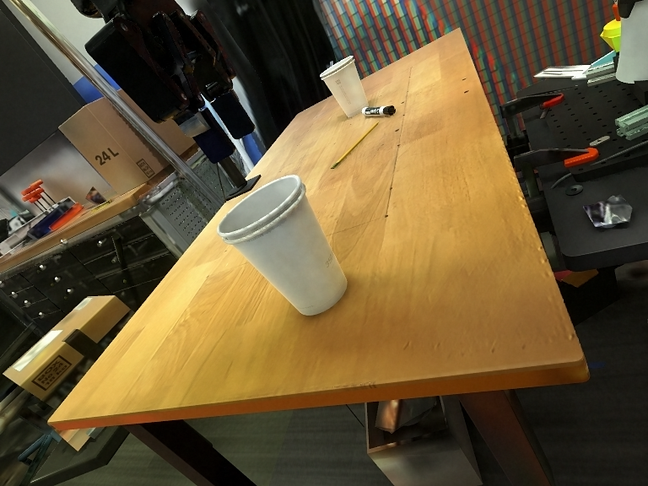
Can you tell me whether pixel (510, 119) or the small plastic bag located at (619, 211) is closer to the camera? Answer: the small plastic bag located at (619, 211)
In the actual world, the small plastic bag located at (619, 211) is how far from pixel (337, 140)? Answer: 543 mm
camera distance: pixel (337, 140) less than the white cup located at (300, 234)? (yes/no) Answer: no
Estimate how far from the lens pixel (428, 283) is. Answer: 323 mm
How far away does pixel (72, 396) sit from the point where this was shot? Answer: 501 mm
